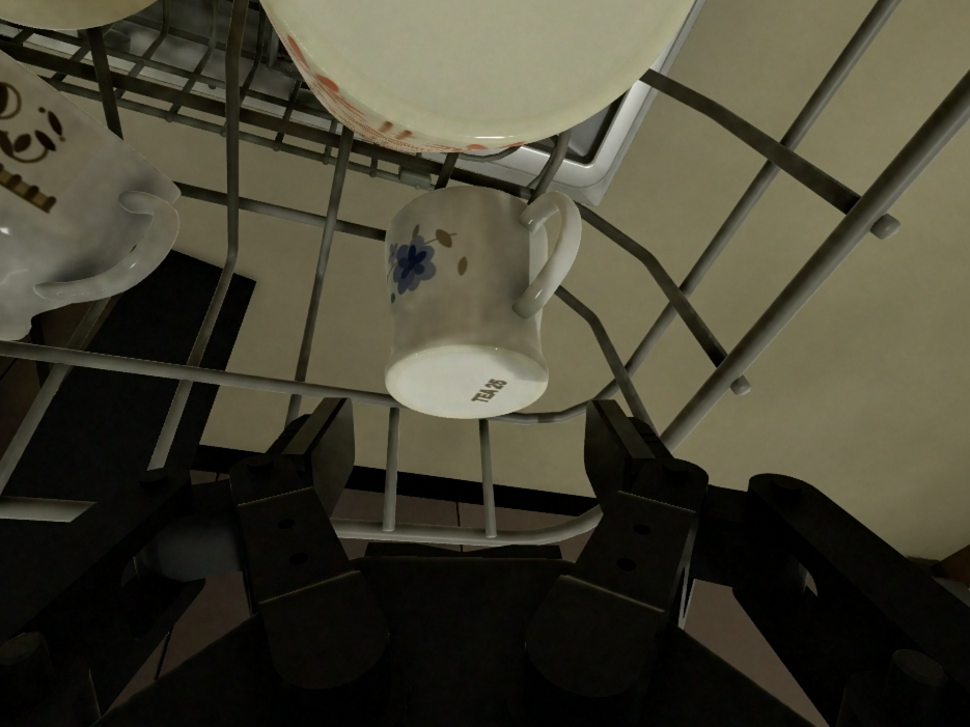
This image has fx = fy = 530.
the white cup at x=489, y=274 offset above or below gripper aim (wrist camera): Up by 0.040 m
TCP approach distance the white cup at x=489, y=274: 0.032 m
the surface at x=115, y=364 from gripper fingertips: 0.116 m
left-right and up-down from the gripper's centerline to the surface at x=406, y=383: Left by 0.021 m, up by 0.004 m
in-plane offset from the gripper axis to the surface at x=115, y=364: Left by 0.113 m, up by 0.012 m
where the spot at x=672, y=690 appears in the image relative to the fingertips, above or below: Below
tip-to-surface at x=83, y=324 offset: Left by 0.130 m, up by 0.023 m, forward by 0.031 m
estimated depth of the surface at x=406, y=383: 0.178 m
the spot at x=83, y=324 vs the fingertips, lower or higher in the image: Higher
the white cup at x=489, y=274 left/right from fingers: Right by 0.006 m
